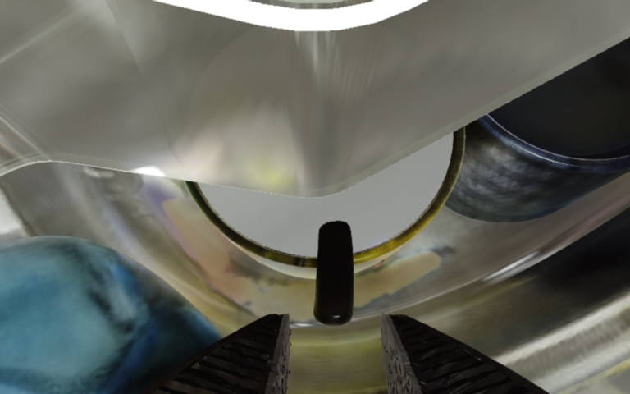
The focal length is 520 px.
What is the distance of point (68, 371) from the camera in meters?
0.117

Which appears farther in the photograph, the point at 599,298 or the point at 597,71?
the point at 597,71

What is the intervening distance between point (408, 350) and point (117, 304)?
0.236 feet

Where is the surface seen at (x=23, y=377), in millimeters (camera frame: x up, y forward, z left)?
(-40, 115, 64)

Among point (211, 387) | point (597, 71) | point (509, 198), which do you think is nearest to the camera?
point (211, 387)

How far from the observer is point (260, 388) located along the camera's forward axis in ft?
0.311

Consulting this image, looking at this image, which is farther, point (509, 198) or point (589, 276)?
point (509, 198)

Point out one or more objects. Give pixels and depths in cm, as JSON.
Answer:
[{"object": "black utensil", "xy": [341, 306], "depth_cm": 13.7}]

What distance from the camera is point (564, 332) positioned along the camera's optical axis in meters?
0.151

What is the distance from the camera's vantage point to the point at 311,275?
0.187m

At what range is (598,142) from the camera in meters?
0.192

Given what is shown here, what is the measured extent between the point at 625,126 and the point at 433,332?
0.132 m

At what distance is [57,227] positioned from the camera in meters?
0.178

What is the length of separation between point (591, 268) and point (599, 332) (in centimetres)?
4.0

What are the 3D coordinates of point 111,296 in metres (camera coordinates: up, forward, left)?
(-0.025, 0.130, 0.051)

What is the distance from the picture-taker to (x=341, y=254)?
6.00 inches

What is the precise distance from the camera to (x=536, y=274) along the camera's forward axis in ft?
0.676
